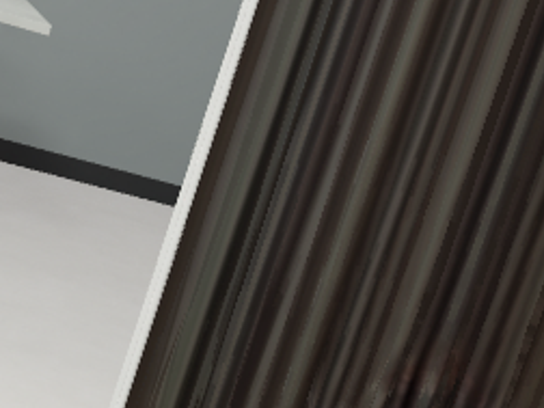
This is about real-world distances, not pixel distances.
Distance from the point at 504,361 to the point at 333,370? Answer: 0.6 ft
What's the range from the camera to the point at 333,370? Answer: 6.5 ft
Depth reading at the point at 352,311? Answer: 6.5 ft
